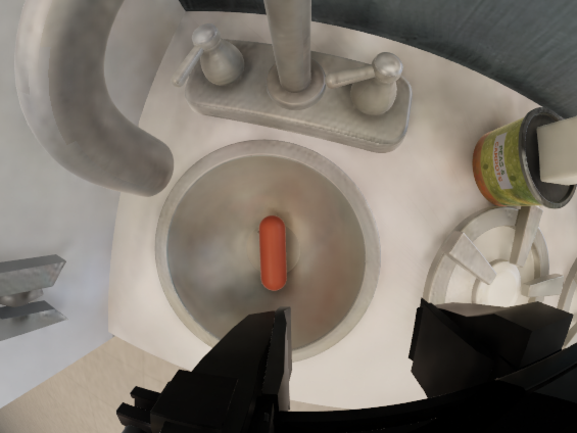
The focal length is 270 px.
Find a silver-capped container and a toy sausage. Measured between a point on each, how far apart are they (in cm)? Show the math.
Silver-capped container: pixel (573, 156), depth: about 8.8 cm
Toy sausage: pixel (276, 255), depth: about 21.0 cm
Difference across the image: about 17.4 cm
Depth difference = 21.0 - 8.8 = 12.2 cm
Straight-line distance = sqrt(difference across the image^2 + depth difference^2) = sqrt(17.4^2 + 12.2^2) = 21.3 cm
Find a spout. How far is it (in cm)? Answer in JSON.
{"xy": [84, 8], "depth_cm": 2.3}
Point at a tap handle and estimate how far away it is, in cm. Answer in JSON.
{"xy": [218, 54], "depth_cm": 13.6}
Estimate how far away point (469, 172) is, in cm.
17.5
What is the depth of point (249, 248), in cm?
23.5
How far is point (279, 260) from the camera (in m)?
0.211
